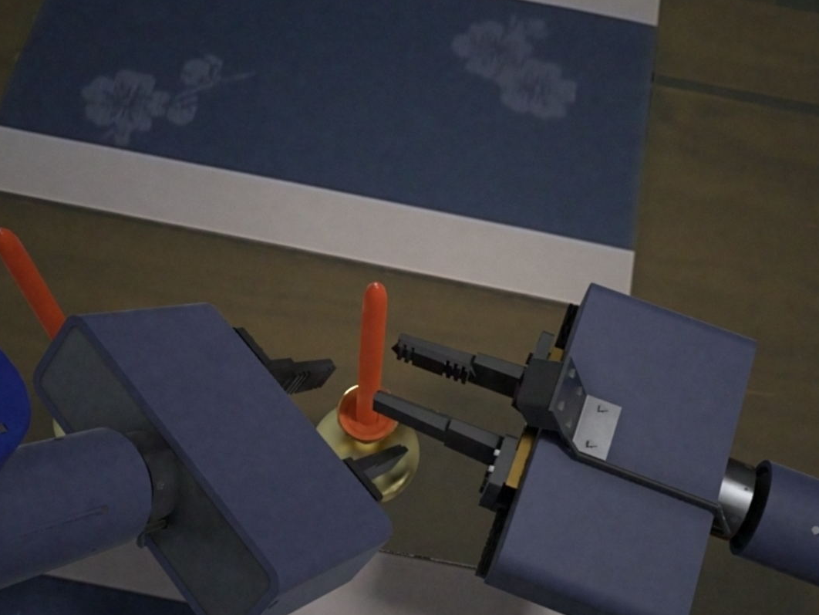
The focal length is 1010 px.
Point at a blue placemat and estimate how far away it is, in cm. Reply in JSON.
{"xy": [487, 129], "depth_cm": 72.2}
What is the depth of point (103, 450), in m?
0.375
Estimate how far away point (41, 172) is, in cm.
68.8
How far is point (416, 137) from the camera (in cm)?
71.6
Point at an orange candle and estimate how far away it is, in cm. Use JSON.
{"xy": [369, 346], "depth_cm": 46.4}
